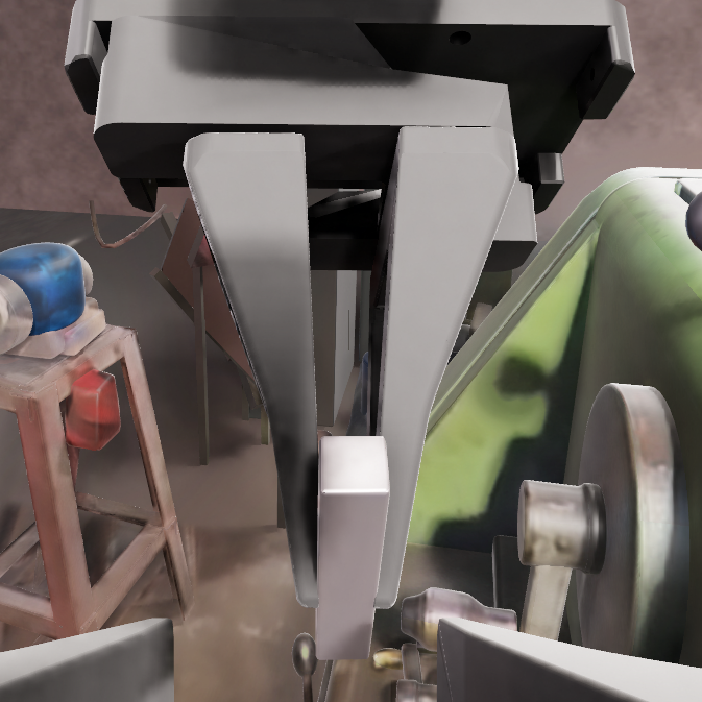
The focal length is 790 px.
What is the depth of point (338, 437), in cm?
11.6
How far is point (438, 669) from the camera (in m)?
0.090
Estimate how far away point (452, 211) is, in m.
0.128
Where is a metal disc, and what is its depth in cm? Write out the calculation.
Position in the image: (580, 541)
Edges: (562, 484), (562, 615)
Apparent size = 615 − 484 = 131 px
Real size ≈ 7.9 cm
Depth = focal length × real size ÷ apparent size = 790 × 7.9 ÷ 131 = 47.6 cm
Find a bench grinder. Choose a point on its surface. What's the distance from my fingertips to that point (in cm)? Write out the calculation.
Where the fingertips would meet: pixel (305, 675), depth ≈ 9.2 cm
Bench grinder: pixel (8, 301), depth ≈ 124.2 cm
Forward = object depth − fingertip depth = 124.2 − 9.2 = 115.0 cm
Right of the fingertips ≈ -47.3 cm
Down from the fingertips ≈ 0.6 cm
Straight-line distance = √(forward² + right² + down²) = √(115.0² + (-47.3)² + 0.6²) = 124.3 cm
